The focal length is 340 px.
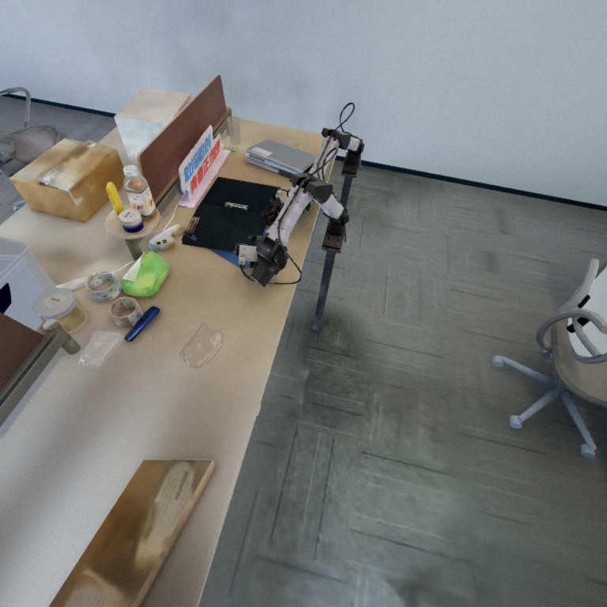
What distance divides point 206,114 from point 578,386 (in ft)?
6.65

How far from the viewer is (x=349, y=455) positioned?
1.62 m

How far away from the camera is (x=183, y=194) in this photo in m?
1.51

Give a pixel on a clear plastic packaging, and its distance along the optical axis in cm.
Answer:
(201, 352), 104.3 cm

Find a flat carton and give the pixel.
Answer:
[130,541]

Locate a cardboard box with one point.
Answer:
(72, 165)

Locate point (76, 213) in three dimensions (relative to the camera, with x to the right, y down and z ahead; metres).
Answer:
(-0.896, -0.357, 1.329)

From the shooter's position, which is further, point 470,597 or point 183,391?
point 470,597

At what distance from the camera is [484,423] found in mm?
1775

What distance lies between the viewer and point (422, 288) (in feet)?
7.55

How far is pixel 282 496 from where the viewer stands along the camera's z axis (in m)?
1.50

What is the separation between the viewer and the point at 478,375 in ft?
6.36

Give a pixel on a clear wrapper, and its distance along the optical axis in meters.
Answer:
[101, 340], 1.031 meters

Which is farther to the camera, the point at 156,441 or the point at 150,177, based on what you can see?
the point at 150,177

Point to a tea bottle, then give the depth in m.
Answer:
(135, 186), 1.075 m

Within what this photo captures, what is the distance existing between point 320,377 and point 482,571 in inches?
41.74

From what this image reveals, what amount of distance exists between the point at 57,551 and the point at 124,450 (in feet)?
0.74

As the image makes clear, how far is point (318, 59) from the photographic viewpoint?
2586 millimetres

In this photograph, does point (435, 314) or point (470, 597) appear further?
point (435, 314)

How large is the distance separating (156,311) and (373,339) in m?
1.30

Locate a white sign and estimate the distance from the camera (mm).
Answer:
(204,153), 1518 mm

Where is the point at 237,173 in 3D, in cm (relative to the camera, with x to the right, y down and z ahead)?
(-32.4, -63.7, 165.2)

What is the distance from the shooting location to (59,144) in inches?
56.08
